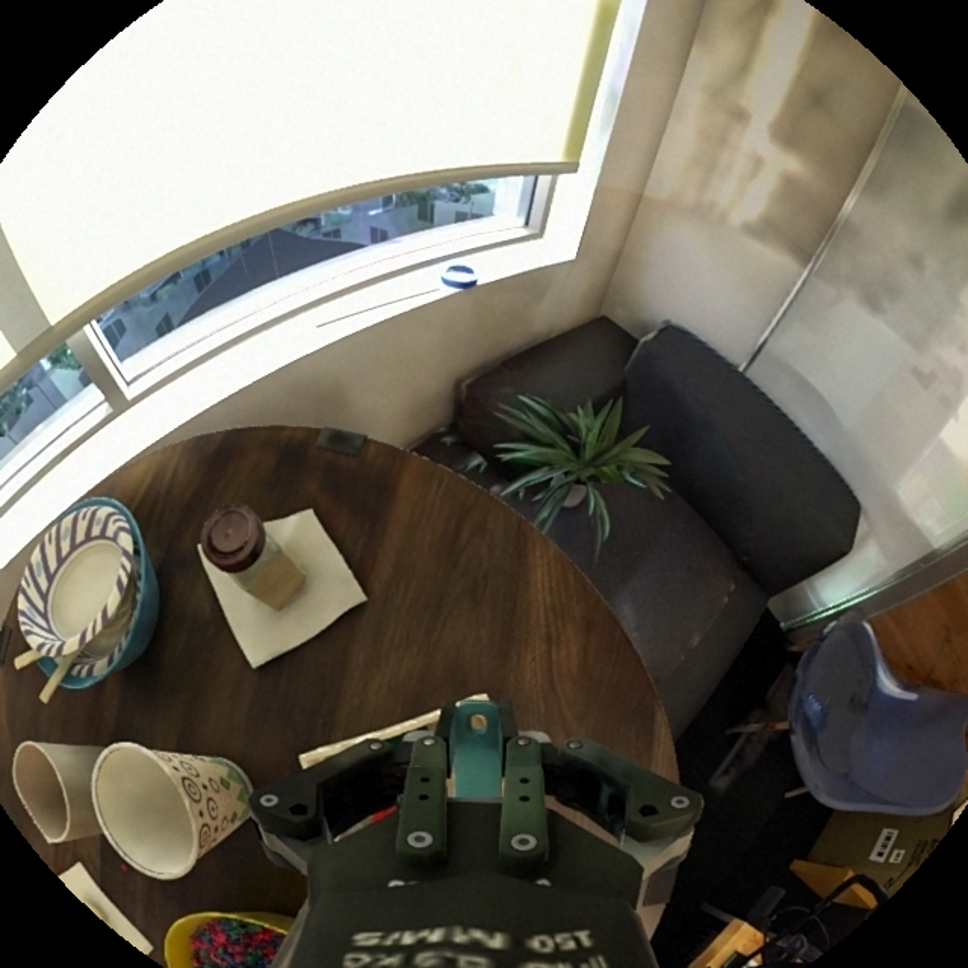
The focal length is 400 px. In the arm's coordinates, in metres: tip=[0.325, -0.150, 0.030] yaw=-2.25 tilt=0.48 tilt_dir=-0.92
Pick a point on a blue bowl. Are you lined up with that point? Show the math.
Blue bowl: pixel (147, 599)
Going straight down, the gripper lands at: (460, 711)
Error right in the image ≈ -0.261 m
Error up in the image ≈ 0.048 m
Image right, in the arm's axes = (cos(yaw), sin(yaw)) = (cos(-2.25), sin(-2.25)) = (-0.628, -0.778)
Image up, in the arm's axes = (-sin(yaw), cos(yaw)) = (0.778, -0.628)
Move = error right × image right + error up × image up = -0.261 × (-0.628, -0.778) + 0.048 × (0.778, -0.628) = (0.201, 0.173) m
Goal = tip + move = (0.325, -0.150) + (0.201, 0.173) = (0.526, 0.023) m
Length of the move = √(0.201² + 0.173²) = 0.265 m
Lined up (within 0.02 m)? 0.265 ≥ 0.02, so no
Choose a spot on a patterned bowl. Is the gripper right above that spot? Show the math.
Patterned bowl: pixel (70, 607)
Going straight down, the gripper lands at: (460, 711)
Error right in the image ≈ -0.363 m
Error up in the image ≈ 0.020 m
Image right, in the arm's axes = (cos(yaw), sin(yaw)) = (cos(-2.25), sin(-2.25)) = (-0.628, -0.778)
Image up, in the arm's axes = (-sin(yaw), cos(yaw)) = (0.778, -0.628)
Move = error right × image right + error up × image up = -0.363 × (-0.628, -0.778) + 0.020 × (0.778, -0.628) = (0.244, 0.270) m
Goal = tip + move = (0.325, -0.150) + (0.244, 0.270) = (0.569, 0.120) m
Length of the move = √(0.244² + 0.270²) = 0.364 m
Lined up (within 0.02 m)? 0.364 ≥ 0.02, so no
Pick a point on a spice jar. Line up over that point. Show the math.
Spice jar: pixel (277, 575)
Going straight down, the gripper lands at: (460, 711)
Error right in the image ≈ -0.139 m
Error up in the image ≈ 0.084 m
Image right, in the arm's axes = (cos(yaw), sin(yaw)) = (cos(-2.25), sin(-2.25)) = (-0.628, -0.778)
Image up, in the arm's axes = (-sin(yaw), cos(yaw)) = (0.778, -0.628)
Move = error right × image right + error up × image up = -0.139 × (-0.628, -0.778) + 0.084 × (0.778, -0.628) = (0.153, 0.055) m
Goal = tip + move = (0.325, -0.150) + (0.153, 0.055) = (0.478, -0.095) m
Length of the move = √(0.153² + 0.055²) = 0.163 m
Lined up to begin with (within 0.02 m)? 0.163 ≥ 0.02, so no
